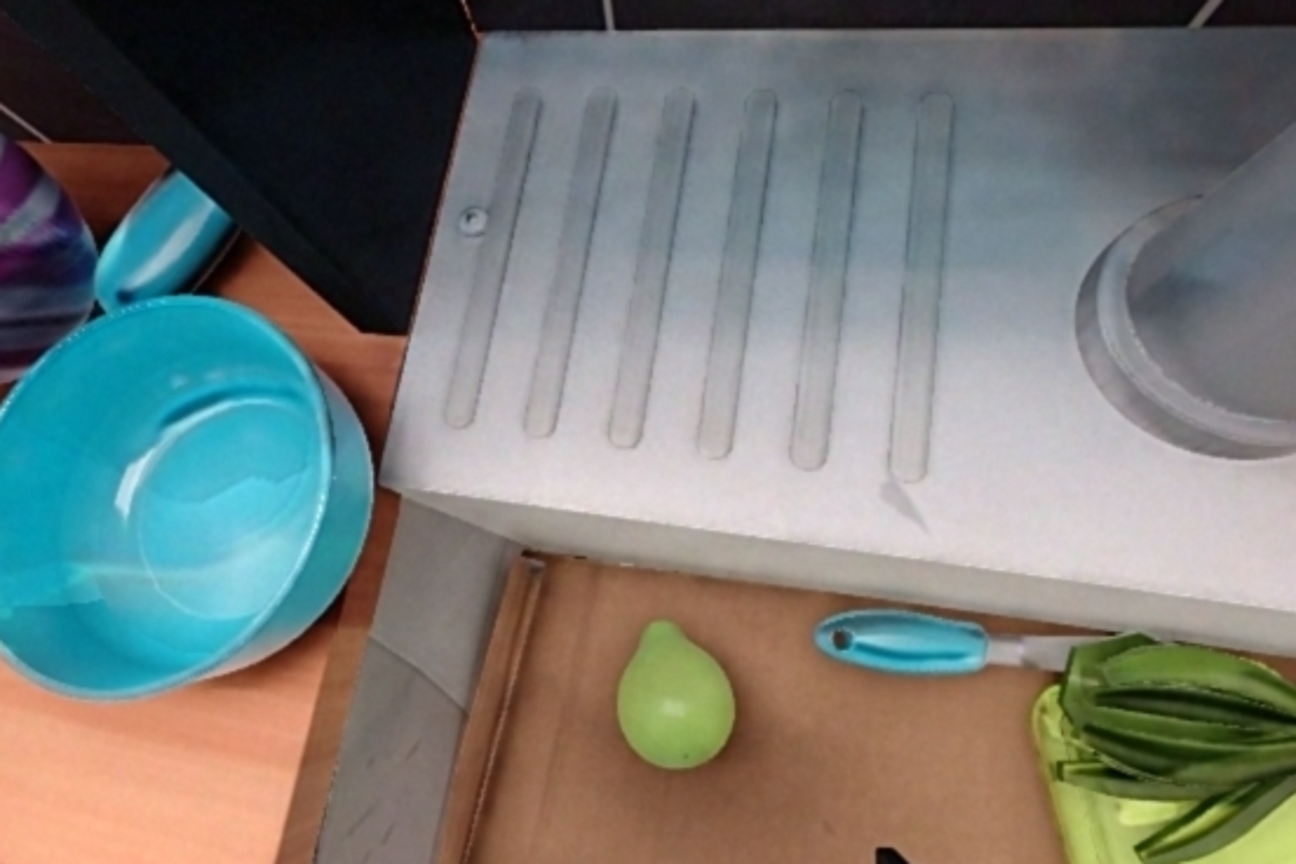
**Question:** gripper aperture needed for the green pear located at (684, 705) in cm? Round it.
**Answer:** Around 4 cm across.

**Question:** Who's closer to the camera, the green pear located at (684, 705) or the blue bowl located at (125, 480)?
**Answer:** The blue bowl, I think.

**Question:** i need the depth for the utensil located at (907, 635)
Answer in cm. Round it.
**Answer:** I'd say 19 cm.

**Question:** Confirm or deny: the blue bowl located at (125, 480) is wider than 5 cm. (yes/no)
**Answer:** Yes

